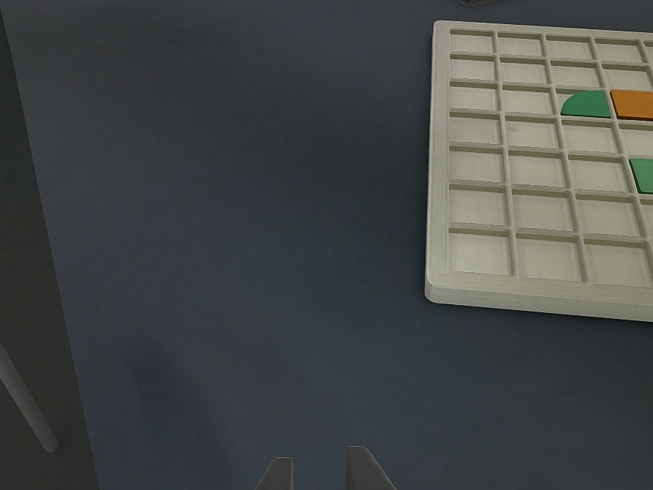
From the camera's point of view, how much farther is the spot at (x=327, y=4) than the spot at (x=631, y=153)? [cm]
Answer: About 12.3 centimetres
The spot at (x=74, y=77) further away than the grid board at (x=540, y=227)? Answer yes or no.
Answer: Yes
Which has the larger depth value, the spot at (x=36, y=126) or the spot at (x=405, y=332)?
Answer: The spot at (x=36, y=126)
